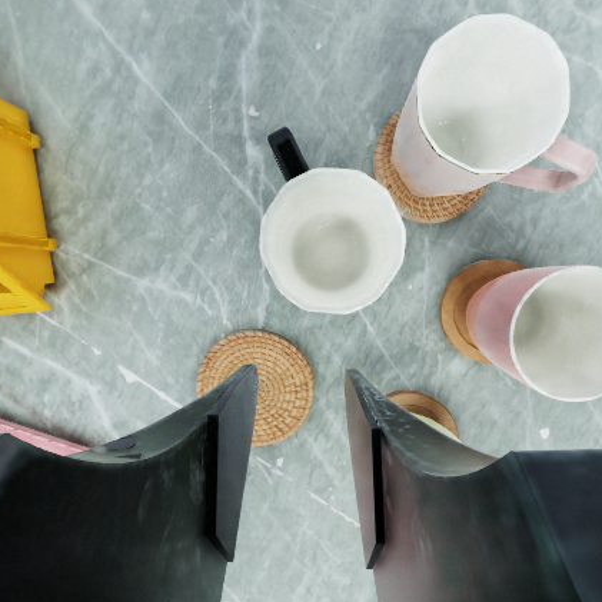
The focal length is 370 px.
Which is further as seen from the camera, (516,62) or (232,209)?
(232,209)

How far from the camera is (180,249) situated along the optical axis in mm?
342

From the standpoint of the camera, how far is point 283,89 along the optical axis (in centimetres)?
32.7

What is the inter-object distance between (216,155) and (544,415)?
376mm

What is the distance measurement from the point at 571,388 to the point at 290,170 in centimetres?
22.5

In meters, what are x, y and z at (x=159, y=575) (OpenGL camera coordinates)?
(-0.025, -0.049, -0.065)

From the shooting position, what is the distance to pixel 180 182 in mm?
338

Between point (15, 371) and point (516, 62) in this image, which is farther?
point (15, 371)

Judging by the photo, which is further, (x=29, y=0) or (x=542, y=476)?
(x=29, y=0)

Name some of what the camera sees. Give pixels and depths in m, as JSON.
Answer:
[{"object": "pink cup", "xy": [545, 331], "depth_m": 0.302}]

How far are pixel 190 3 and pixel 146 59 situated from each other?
0.06 meters

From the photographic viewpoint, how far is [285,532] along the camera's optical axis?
0.35 meters

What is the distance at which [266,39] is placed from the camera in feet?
1.06

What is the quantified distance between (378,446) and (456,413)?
290 millimetres

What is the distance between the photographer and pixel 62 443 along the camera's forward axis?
1.130ft

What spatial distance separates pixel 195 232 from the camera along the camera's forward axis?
0.34 m

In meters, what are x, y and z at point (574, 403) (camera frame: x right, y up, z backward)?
(0.248, -0.094, -0.329)

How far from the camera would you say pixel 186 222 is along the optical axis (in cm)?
34.0
